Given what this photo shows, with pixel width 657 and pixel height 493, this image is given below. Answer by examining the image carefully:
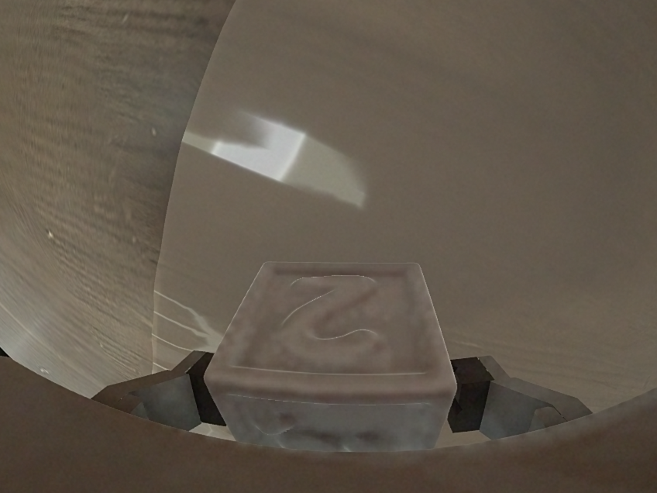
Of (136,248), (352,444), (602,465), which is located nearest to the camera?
(602,465)

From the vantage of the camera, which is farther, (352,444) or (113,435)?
(352,444)

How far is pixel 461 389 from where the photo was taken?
2.73 inches

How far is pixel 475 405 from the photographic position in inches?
2.73

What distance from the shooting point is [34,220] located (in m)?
0.11

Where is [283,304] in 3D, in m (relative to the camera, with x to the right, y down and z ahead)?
(-0.012, 0.016, 0.083)

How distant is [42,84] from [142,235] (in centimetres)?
9.0

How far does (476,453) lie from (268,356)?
4.7 cm

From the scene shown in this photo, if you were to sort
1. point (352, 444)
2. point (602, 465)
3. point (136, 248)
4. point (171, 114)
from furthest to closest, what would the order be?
point (136, 248) > point (171, 114) > point (352, 444) > point (602, 465)

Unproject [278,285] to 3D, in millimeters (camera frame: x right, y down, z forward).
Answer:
(-15, 12, 92)

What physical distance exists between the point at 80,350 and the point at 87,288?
0.233 feet

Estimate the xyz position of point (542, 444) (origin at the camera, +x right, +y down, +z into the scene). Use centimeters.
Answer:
(3.2, 3.1, 3.2)

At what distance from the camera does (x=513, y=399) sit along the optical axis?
61 millimetres

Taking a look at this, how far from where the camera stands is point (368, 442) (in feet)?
0.20

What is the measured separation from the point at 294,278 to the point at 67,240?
0.12 m

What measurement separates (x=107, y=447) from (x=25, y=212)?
16.3 cm

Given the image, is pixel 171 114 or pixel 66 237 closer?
pixel 171 114

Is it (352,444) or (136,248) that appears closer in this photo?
(352,444)

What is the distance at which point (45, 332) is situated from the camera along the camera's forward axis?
157mm

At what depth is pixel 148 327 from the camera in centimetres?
13.1

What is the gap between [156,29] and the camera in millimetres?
74

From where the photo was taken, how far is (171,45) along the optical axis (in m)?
0.08

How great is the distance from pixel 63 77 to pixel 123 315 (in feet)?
0.37
